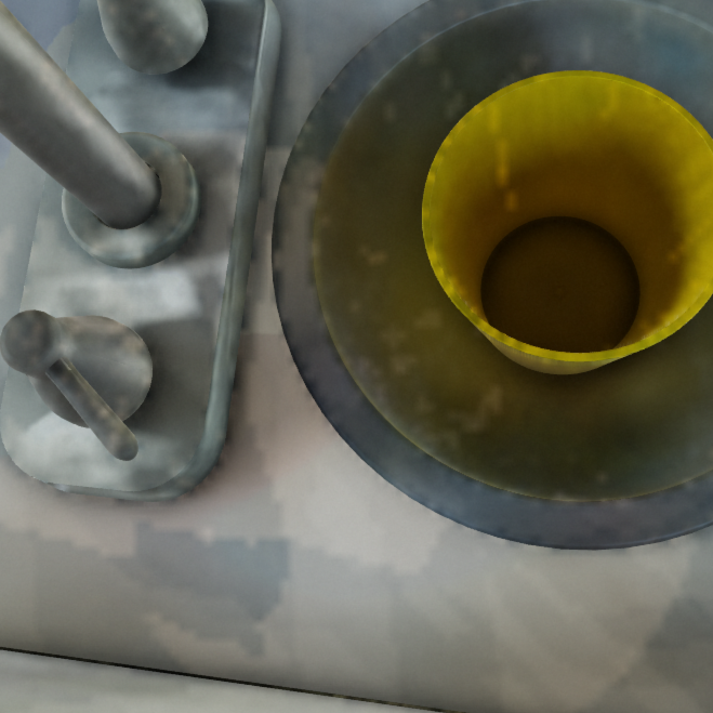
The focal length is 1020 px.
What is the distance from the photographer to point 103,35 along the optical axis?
29.2 centimetres

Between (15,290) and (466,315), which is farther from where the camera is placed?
(15,290)

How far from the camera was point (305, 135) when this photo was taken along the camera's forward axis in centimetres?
29.3

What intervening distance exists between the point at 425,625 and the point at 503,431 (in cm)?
7.5

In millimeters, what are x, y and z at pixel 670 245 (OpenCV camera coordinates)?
(91, -32, 297)

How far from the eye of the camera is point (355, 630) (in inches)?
10.47

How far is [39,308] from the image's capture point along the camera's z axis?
27.7 cm

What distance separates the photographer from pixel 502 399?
32.7cm

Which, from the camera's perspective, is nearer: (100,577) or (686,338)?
(100,577)

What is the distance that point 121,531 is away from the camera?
0.279 metres

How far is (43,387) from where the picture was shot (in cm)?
23.6

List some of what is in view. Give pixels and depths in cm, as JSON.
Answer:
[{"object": "yellow container", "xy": [565, 274], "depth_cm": 33.6}]

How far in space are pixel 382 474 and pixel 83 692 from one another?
9.0 cm

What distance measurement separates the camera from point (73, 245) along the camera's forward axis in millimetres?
280

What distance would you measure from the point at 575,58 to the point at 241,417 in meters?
0.151

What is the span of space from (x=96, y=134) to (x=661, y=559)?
0.561ft

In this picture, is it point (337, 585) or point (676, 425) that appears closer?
point (337, 585)

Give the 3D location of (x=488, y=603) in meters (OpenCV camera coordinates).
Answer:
(0.033, 0.062, 0.263)
